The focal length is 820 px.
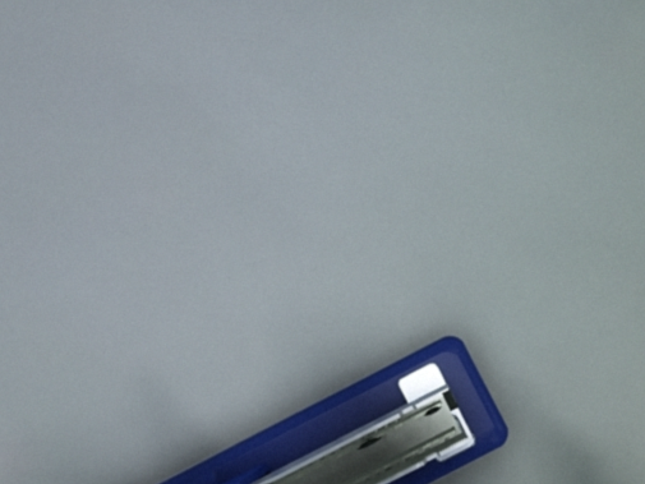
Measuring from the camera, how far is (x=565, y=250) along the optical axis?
247 mm

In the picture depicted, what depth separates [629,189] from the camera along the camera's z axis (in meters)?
0.246

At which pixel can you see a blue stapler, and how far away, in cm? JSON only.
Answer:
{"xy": [438, 391], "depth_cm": 21.7}

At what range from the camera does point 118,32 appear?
0.265 metres

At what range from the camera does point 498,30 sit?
10.00 inches

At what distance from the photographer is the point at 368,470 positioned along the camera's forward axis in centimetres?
22.4

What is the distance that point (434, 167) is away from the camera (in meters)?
0.253

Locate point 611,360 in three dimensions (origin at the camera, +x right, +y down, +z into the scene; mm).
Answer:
(87, 36, 243)

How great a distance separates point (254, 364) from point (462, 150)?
91mm

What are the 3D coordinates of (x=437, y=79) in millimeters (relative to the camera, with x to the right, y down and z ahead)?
(36, -50, 255)

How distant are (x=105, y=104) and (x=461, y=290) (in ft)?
0.410

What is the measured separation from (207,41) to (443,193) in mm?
88

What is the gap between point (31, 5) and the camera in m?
0.269

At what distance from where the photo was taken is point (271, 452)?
0.242 meters

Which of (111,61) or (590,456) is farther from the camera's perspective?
(111,61)

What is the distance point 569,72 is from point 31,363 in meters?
0.188
